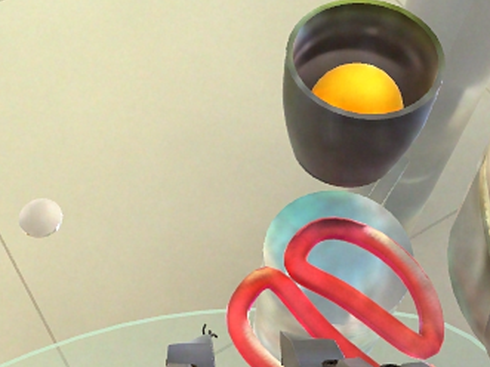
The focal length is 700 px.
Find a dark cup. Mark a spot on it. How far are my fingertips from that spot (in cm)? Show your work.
Where the fingertips would meet: pixel (243, 341), depth ≈ 23.4 cm
Dark cup: pixel (384, 33), depth ≈ 29.2 cm
Ahead = object depth − fingertip depth = 29.2 − 23.4 = 5.8 cm
Right of the fingertips ≈ 6.1 cm
Down from the fingertips ≈ -11.8 cm
Distance = √(ahead² + right² + down²) = √(5.8² + 6.1² + (-11.8)²) = 14.5 cm
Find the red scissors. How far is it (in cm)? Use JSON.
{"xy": [262, 363], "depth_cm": 25.7}
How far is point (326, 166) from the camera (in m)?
0.287
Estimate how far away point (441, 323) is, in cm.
26.4
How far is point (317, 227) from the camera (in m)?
0.282
